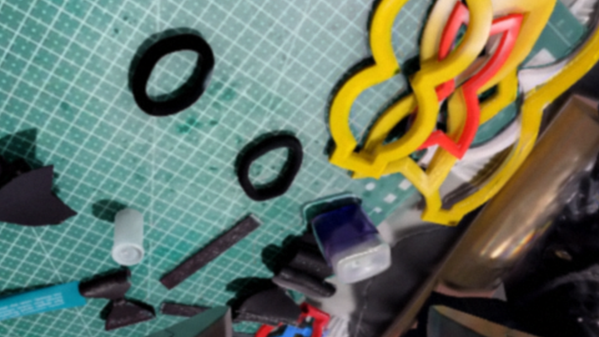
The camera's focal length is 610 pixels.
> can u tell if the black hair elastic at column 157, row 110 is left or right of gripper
left
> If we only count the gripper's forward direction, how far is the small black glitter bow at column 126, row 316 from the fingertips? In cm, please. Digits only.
18.5
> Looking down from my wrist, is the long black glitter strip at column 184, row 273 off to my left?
Yes.
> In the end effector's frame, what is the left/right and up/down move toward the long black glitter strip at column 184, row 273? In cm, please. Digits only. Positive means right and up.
(-8.2, -8.2)
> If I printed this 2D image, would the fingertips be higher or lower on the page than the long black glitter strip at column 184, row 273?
Lower.
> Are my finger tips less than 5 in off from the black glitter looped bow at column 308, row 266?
No.
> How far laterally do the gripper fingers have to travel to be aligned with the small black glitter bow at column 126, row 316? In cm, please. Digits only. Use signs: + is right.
-12.1
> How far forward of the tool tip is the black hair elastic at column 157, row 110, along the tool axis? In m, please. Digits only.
0.137
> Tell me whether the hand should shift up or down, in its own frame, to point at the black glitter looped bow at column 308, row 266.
down
